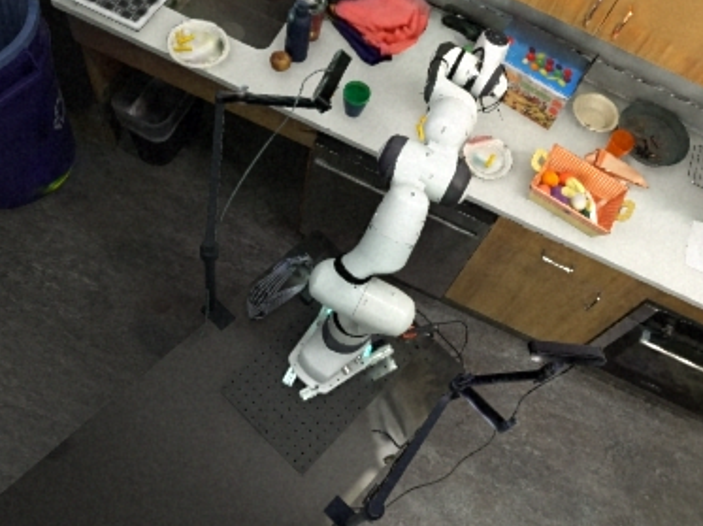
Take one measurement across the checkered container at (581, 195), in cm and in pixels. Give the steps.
Actual span ~ 30.8 cm
Opposite edges: (531, 165), (623, 220)
Span in the image = sqrt((623 - 531)**2 + (220 - 165)**2) = 107 px
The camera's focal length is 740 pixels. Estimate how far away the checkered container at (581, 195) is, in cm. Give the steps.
Depth = focal length * actual span / span in the image = 740 * 30.8 / 107 = 213.0 cm
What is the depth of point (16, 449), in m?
2.385
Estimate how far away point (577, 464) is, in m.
2.777
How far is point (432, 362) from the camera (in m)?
2.060
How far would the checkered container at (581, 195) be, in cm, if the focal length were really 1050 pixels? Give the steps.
Depth = focal length * actual span / span in the image = 1050 * 30.8 / 107 = 302.2 cm
